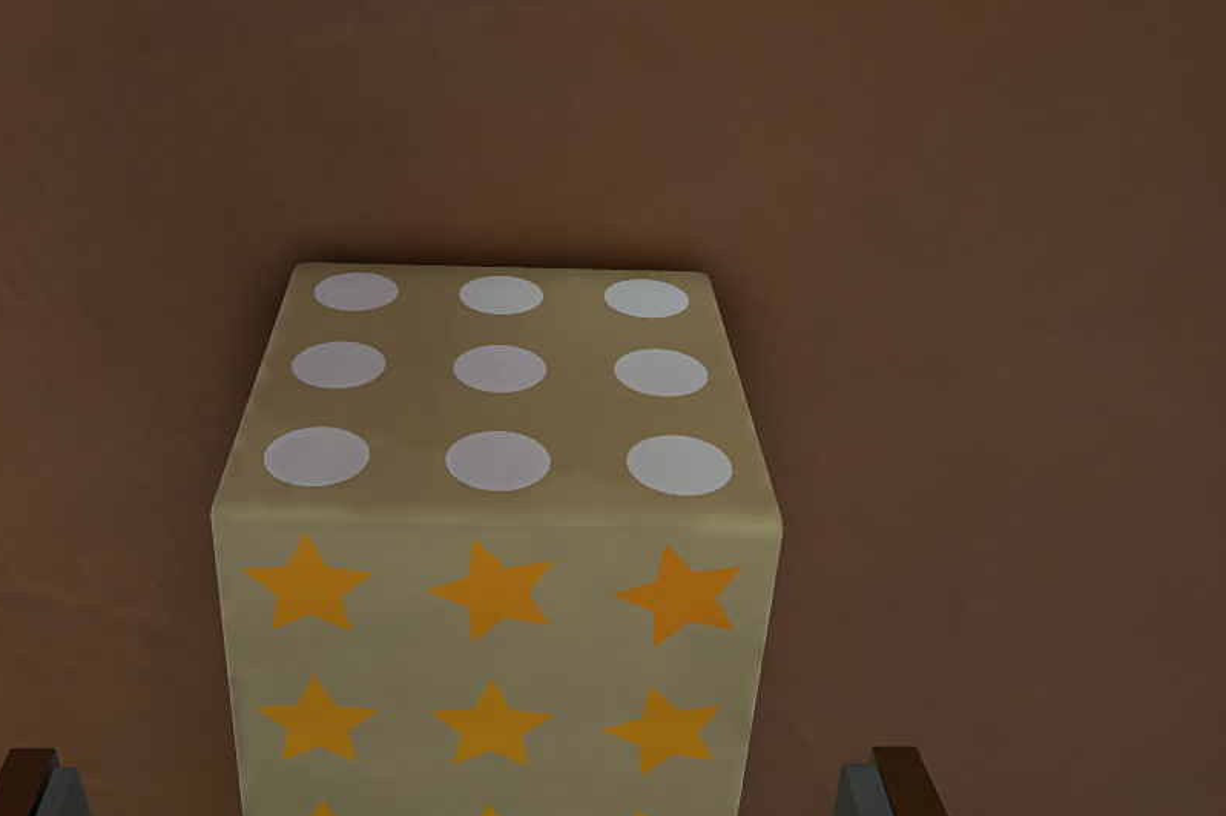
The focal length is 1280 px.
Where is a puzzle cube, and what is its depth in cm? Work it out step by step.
Pixel: (485, 540)
Opposite edges: (216, 573), (772, 587)
Size in the image = √((772 − 216)² + (587 − 573)²) = 556 px
Real size ≈ 5.2 cm
Depth = focal length × real size / size in the image = 1280 × 5.2 / 556 = 12.0 cm
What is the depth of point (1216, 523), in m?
0.180
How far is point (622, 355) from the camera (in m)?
0.142
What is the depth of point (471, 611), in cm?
12.1
